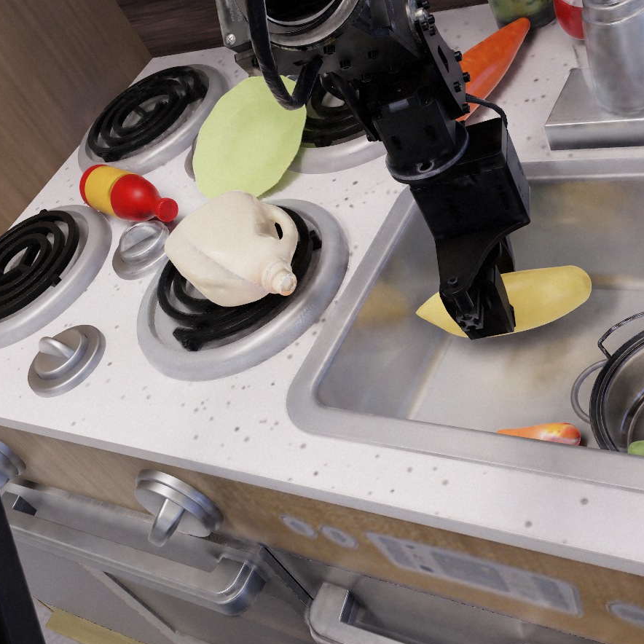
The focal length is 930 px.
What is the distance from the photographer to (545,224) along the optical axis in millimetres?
518

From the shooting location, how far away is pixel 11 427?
58.3cm

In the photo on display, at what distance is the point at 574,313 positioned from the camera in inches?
20.38

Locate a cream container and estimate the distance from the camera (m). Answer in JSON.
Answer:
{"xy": [205, 245], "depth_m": 0.507}

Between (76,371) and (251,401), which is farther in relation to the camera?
(76,371)

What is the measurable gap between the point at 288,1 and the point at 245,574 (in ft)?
1.25

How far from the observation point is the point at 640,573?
34.5 cm

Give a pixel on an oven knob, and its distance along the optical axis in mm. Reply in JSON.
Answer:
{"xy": [168, 505], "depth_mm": 522}

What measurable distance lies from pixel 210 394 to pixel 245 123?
0.23 m

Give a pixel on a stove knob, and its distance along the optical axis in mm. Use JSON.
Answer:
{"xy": [64, 346], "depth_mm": 565}

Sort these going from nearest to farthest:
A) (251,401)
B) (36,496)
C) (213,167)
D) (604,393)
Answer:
(604,393) < (251,401) < (213,167) < (36,496)

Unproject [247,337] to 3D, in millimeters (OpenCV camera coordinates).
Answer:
(-40, 8, 502)

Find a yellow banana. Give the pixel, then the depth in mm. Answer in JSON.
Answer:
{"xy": [560, 289], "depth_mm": 478}

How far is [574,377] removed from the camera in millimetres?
488

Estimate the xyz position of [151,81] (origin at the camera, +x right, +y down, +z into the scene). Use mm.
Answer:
(-142, -201, 778)

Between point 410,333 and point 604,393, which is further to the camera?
point 410,333

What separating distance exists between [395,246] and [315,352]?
8.0cm

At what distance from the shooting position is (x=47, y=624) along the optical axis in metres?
1.20

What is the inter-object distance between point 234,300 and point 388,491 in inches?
5.74

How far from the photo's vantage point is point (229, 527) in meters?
0.56

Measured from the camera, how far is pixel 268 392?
0.48 metres
